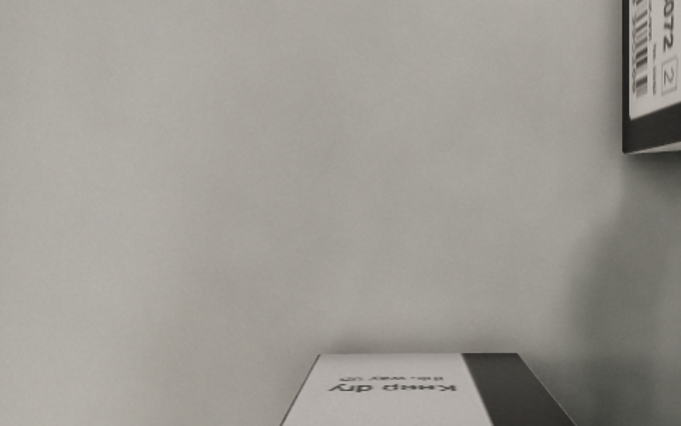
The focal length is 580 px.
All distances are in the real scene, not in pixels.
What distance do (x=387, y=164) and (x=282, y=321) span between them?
0.141ft

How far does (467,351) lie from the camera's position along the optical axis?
0.130 m

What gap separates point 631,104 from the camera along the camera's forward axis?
4.77 inches

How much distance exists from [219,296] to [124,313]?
23mm

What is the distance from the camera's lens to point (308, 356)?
0.134 metres

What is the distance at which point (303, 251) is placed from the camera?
13.4cm

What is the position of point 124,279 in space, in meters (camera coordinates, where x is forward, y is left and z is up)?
(0.139, 0.049, -0.016)

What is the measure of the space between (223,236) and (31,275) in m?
0.045

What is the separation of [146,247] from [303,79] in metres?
0.052

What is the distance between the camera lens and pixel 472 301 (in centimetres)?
13.0

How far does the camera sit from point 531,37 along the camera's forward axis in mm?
129

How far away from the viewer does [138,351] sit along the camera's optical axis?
0.454 feet

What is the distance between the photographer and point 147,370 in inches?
5.44

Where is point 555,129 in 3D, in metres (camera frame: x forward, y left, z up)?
(0.128, -0.048, 0.018)

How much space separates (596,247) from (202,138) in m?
0.091

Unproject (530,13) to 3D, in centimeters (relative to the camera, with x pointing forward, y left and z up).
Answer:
(12.9, -4.1, 4.1)

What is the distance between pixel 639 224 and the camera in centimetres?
12.6
